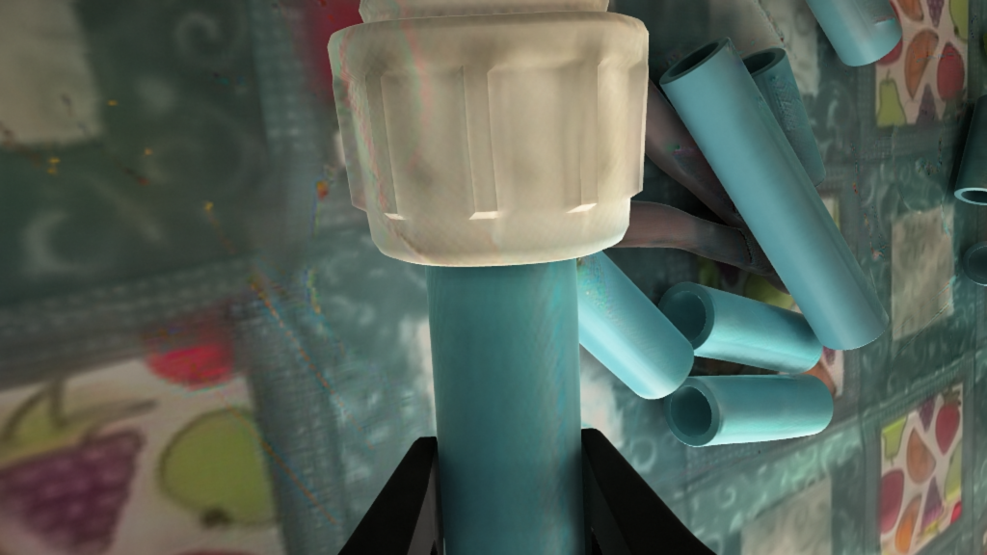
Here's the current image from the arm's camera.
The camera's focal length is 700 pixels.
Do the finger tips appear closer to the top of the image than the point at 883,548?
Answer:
Yes.
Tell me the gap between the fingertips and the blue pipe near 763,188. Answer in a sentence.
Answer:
The fingertips are 122 mm from the blue pipe near 763,188.
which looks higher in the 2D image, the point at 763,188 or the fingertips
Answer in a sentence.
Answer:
In the 2D image, the point at 763,188 appears higher than the fingertips.
